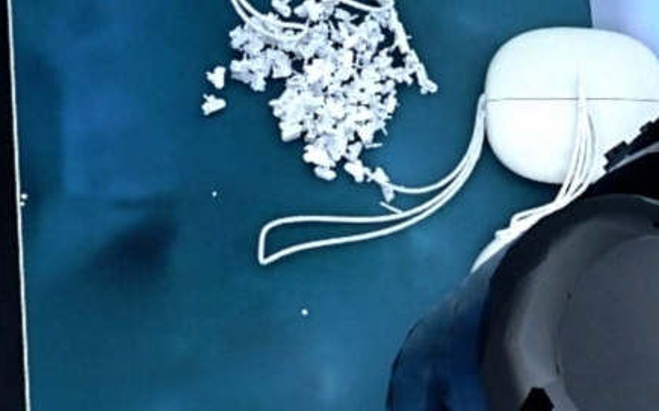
Measured in 3D, the distance from pixel (306,331) to pixel (553,117) is 17.7 centimeters.
The z-distance from the camera to pixel (561,71) is 55.0 centimeters.
Pixel (553,117) has a depth from the camera of 54.6 centimeters.
By my estimate, pixel (244,92) is 57.2 centimeters from the camera.
